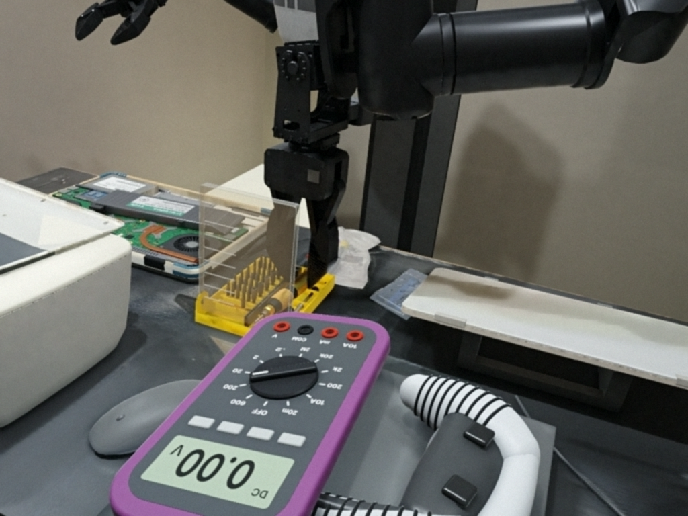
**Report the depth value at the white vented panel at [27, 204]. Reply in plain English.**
Somewhere near 0.616 meters.

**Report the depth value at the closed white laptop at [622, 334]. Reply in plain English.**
Somewhere near 0.617 meters.

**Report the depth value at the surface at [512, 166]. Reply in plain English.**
Somewhere near 1.733 meters.

